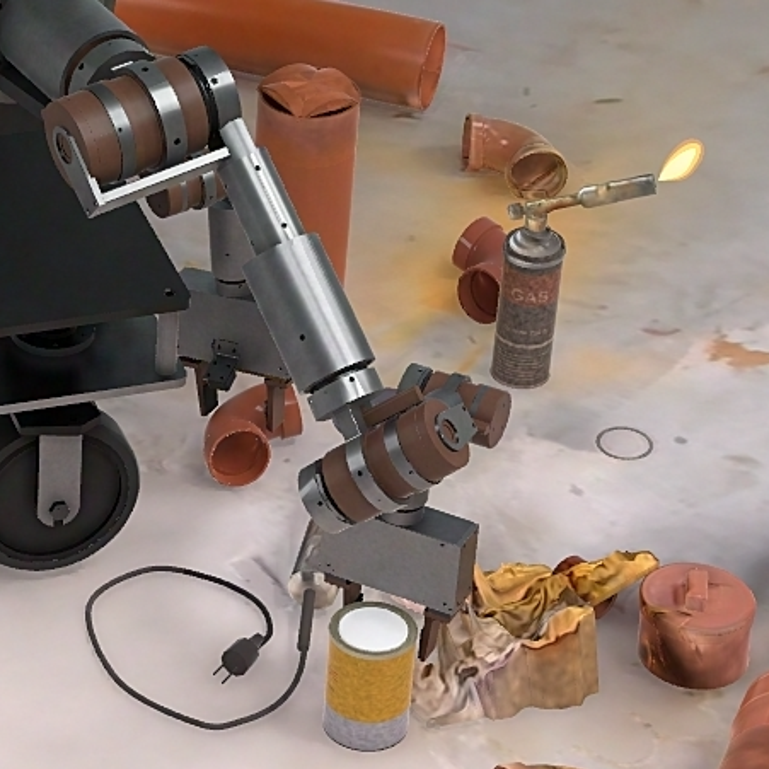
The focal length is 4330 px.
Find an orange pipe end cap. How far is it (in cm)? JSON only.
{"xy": [696, 650], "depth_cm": 428.8}
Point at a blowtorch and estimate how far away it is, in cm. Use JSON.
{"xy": [532, 242], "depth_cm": 462.8}
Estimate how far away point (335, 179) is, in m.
4.615
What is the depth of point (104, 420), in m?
4.361
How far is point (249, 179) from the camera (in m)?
3.771
